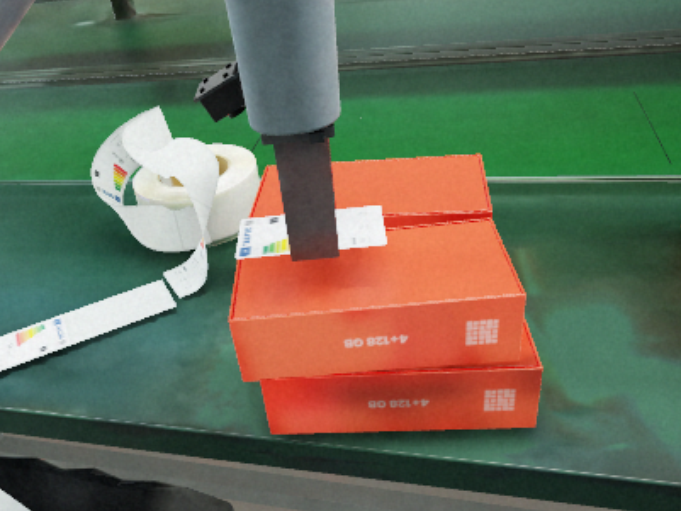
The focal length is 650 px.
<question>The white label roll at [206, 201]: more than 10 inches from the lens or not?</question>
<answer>Yes.</answer>
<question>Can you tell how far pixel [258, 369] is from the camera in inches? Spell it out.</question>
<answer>Seventeen inches.</answer>
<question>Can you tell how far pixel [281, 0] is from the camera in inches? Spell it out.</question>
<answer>Eleven inches.</answer>
